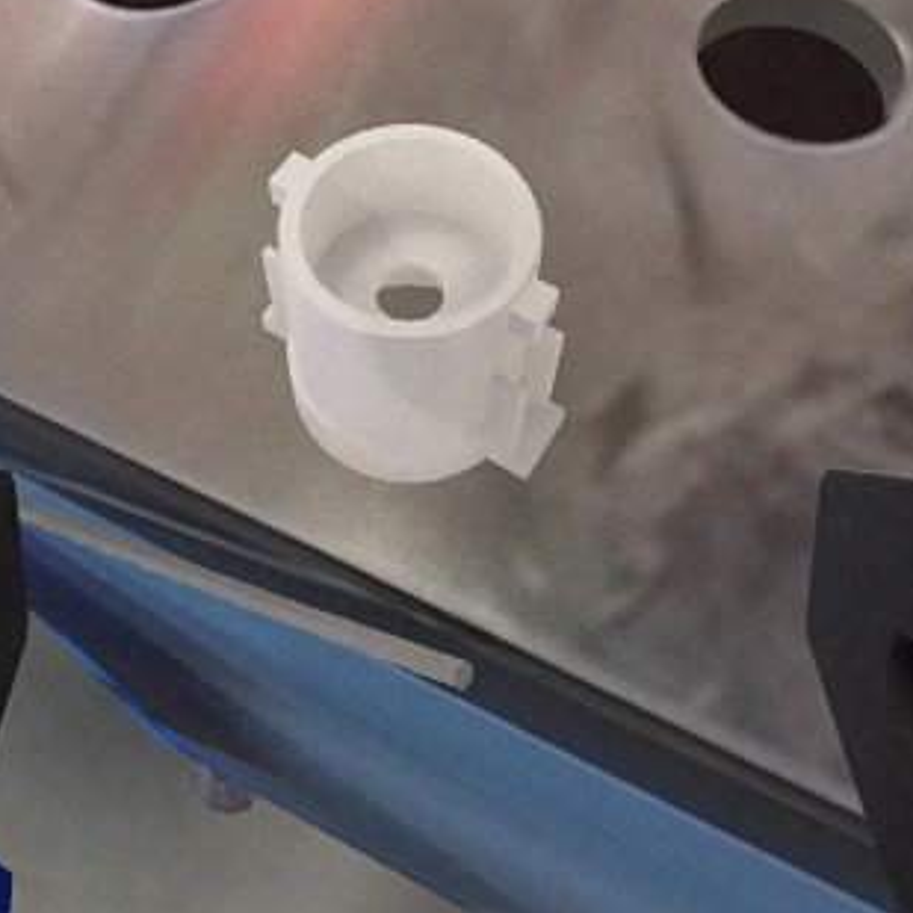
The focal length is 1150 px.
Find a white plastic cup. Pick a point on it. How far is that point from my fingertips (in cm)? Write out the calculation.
Where the fingertips would meet: pixel (417, 549), depth ≈ 8.9 cm
White plastic cup: pixel (426, 217), depth ≈ 17.3 cm
Forward = object depth - fingertip depth = 17.3 - 8.9 = 8.4 cm
Right of the fingertips ≈ 0.2 cm
Down from the fingertips ≈ -3.2 cm
Distance = √(forward² + right² + down²) = √(8.4² + 0.2² + (-3.2)²) = 9.0 cm
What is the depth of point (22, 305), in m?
0.196
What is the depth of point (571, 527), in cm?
17.5
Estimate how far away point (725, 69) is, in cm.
79.9
